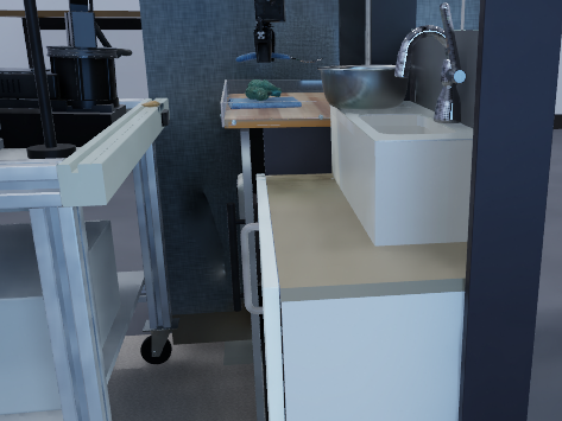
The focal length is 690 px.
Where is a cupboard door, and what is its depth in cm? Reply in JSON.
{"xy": [277, 404], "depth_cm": 58.5}
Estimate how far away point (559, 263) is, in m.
2.000
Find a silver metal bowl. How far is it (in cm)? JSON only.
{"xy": [368, 82], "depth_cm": 82.2}
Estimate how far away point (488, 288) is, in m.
0.567
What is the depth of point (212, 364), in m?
1.394
